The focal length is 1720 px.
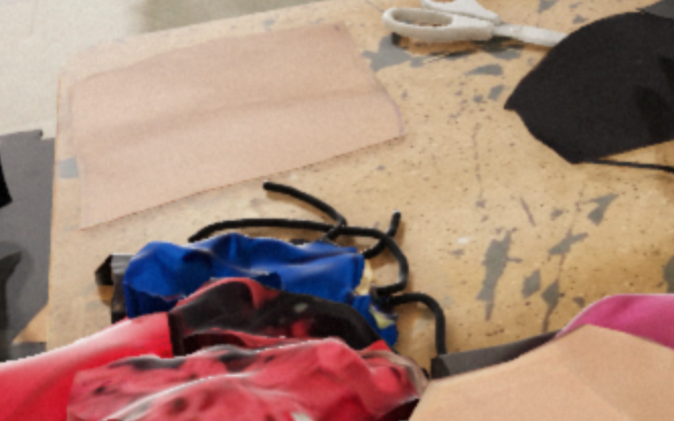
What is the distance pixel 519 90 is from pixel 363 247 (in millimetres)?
219

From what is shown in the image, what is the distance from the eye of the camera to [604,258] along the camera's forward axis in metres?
1.139

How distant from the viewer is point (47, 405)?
95.6 cm

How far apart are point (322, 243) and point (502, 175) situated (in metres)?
0.153

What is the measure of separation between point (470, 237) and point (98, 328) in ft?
0.851

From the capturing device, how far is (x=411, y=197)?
122.7cm

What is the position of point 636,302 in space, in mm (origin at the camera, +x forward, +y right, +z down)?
(933, 162, 50)

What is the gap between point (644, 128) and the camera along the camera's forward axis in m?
1.251

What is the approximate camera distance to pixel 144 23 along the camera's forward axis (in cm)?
321.9

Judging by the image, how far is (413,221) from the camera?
1202mm

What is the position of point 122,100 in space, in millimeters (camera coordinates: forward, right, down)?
(1394, -175, -90)

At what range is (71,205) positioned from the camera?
1280 mm

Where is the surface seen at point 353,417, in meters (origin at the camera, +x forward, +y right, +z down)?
(0.902, 0.008, 0.108)

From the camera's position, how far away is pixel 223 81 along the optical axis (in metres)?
1.396

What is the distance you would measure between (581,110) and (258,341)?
0.426 m

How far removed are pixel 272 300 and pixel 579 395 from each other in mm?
224

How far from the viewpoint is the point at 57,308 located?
1.176m
